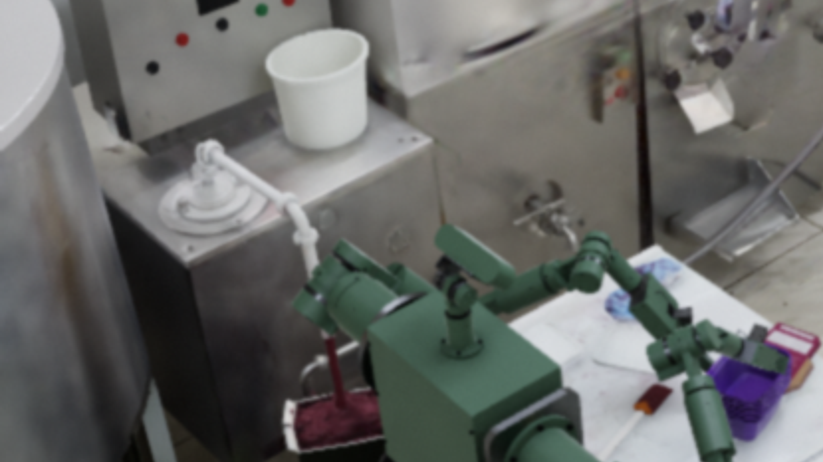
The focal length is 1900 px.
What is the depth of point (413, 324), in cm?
309.8
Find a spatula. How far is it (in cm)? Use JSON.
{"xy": [649, 403], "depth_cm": 369.0}
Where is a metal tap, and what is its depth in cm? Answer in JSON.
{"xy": [556, 217], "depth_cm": 467.6}
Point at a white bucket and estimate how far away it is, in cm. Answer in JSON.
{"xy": [306, 84], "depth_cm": 417.5}
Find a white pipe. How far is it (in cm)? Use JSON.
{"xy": [288, 201], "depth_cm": 384.2}
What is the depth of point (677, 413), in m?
3.673
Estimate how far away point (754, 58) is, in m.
5.081
